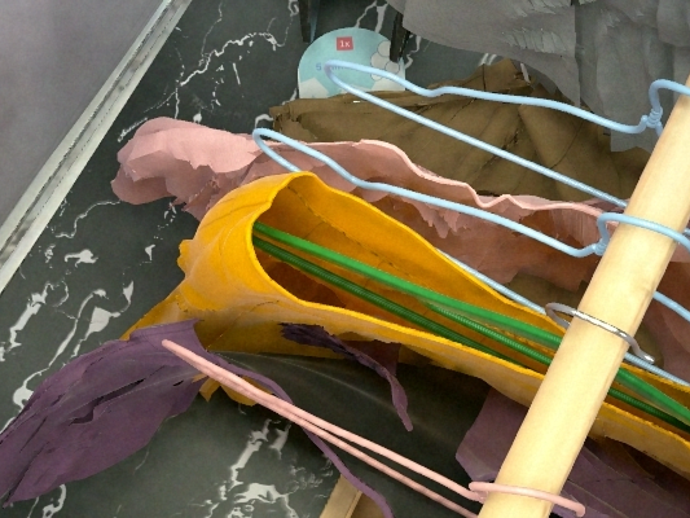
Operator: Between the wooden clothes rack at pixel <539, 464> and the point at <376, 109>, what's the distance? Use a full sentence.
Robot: As the crow flies, the wooden clothes rack at pixel <539, 464> to the point at <376, 109> is 64.2 centimeters.
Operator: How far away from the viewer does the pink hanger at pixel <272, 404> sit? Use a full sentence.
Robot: Along the camera's viewing axis, the pink hanger at pixel <272, 404> is 110.1 centimeters out.
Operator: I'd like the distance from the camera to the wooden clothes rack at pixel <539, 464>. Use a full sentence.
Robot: The range from the camera to the wooden clothes rack at pixel <539, 464> is 87.4 centimeters.
